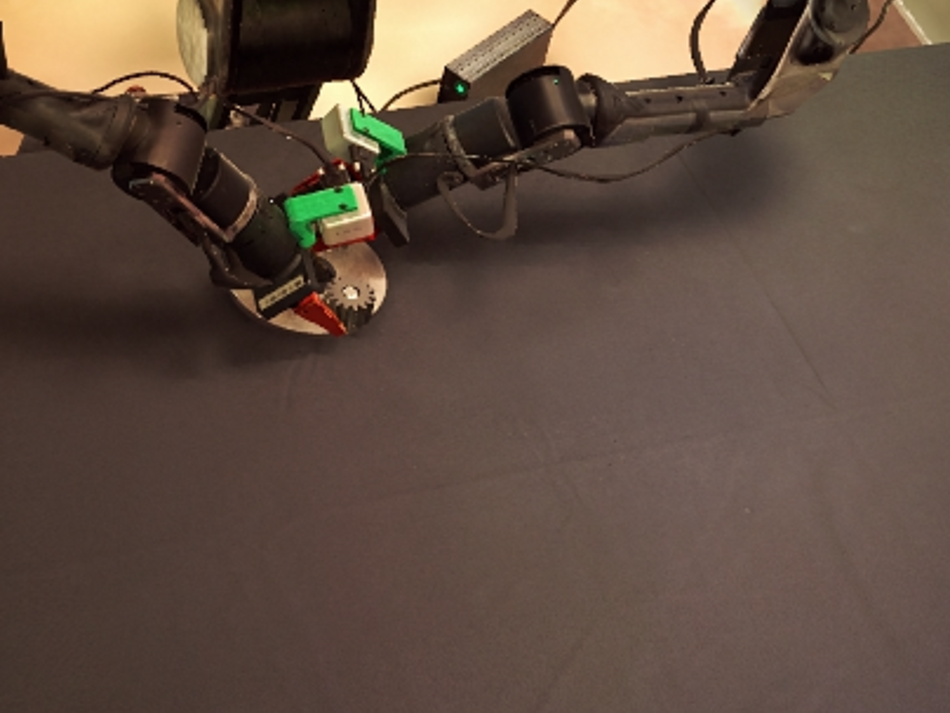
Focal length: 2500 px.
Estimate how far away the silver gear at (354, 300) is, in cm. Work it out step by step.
Physical size ~ 4.4 cm
Edges: (334, 277), (369, 318)
Size in pixels = sqrt((369 - 334)**2 + (318 - 277)**2) = 54 px
Depth = focal length * physical size / size in pixels = 2500 * 4.4 / 54 = 203.7 cm
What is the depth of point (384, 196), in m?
2.099
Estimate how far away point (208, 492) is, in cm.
194.8
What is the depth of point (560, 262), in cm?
221.7
